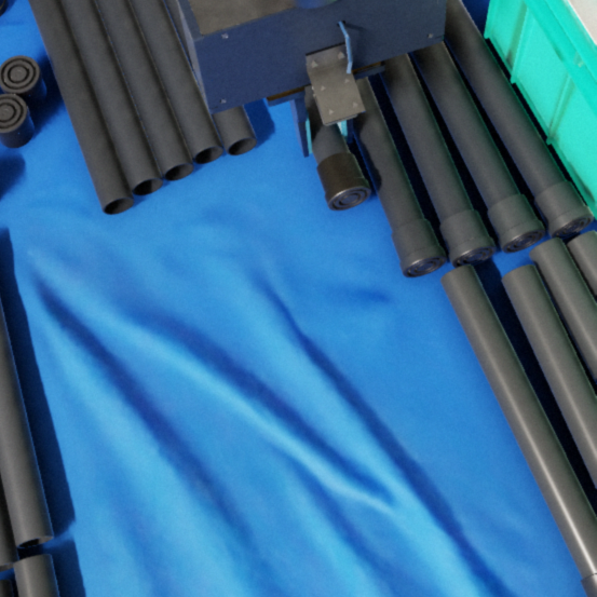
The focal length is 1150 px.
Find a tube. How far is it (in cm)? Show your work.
Position in the image: (460, 295)
Edges: (510, 427), (544, 411)
Size in the image = sqrt((544 - 510)^2 + (427 - 411)^2) = 38 px
True size: about 2.4 cm
Depth = focal length * true size / size in the image = 1150 * 2.4 / 38 = 72.6 cm
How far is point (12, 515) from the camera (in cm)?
75.0
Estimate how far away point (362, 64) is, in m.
0.740
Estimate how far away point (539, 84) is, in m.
0.824
